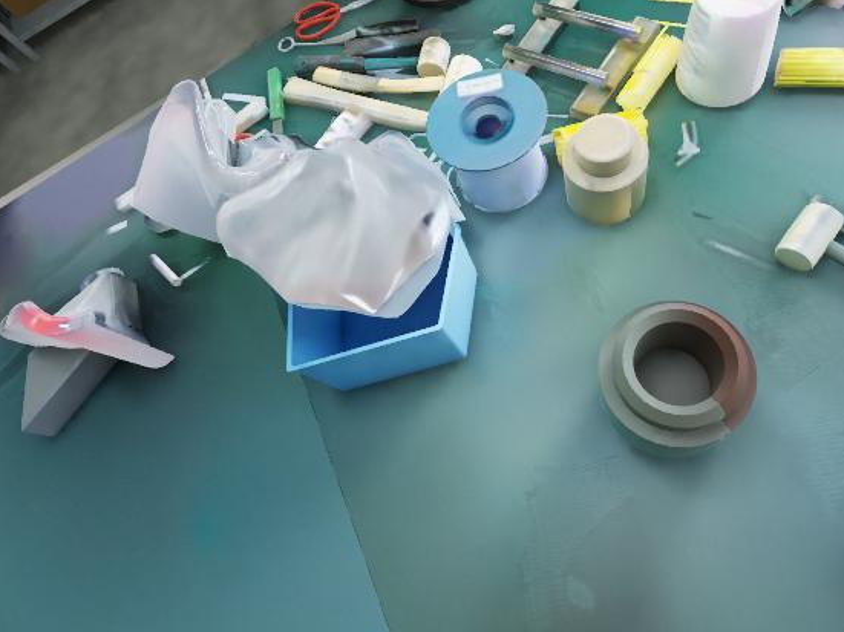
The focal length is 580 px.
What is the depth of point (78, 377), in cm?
85.9
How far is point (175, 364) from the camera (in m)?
0.88
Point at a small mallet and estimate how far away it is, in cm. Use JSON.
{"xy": [437, 66], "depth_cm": 93.1}
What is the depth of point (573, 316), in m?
0.76
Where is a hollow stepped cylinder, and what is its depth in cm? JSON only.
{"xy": [664, 374], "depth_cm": 64.8}
